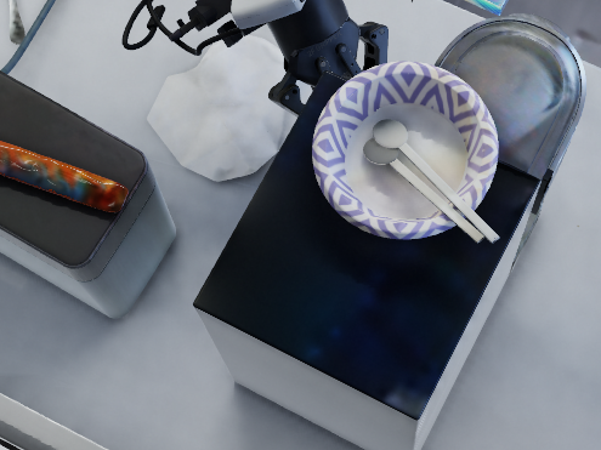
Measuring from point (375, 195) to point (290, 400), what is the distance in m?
0.295

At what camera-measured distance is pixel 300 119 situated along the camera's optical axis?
1.130 metres

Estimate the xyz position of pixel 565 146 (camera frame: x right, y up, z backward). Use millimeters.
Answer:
(214, 64, -1110)

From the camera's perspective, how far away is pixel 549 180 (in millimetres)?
1103

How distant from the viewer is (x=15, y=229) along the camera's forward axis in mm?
1233

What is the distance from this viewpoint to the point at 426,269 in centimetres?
108.6

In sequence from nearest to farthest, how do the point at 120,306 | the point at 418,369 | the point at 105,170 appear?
the point at 418,369 → the point at 105,170 → the point at 120,306

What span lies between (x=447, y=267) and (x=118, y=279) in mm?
384

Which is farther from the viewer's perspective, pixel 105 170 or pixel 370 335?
pixel 105 170

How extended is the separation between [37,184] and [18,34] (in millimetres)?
352

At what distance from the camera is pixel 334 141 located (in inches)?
43.10

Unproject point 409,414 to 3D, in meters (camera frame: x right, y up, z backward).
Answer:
(0.084, -0.146, -1.052)

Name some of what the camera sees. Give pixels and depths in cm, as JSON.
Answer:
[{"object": "long orange bar", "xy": [105, 200], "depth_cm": 122.8}, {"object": "white utensil", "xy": [387, 131], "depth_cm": 110.5}]

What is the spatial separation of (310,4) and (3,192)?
331mm

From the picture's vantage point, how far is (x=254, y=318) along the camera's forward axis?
108.1 centimetres

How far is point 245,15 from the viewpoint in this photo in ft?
3.988

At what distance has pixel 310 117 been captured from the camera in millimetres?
1130

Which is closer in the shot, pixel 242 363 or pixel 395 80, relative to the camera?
pixel 395 80
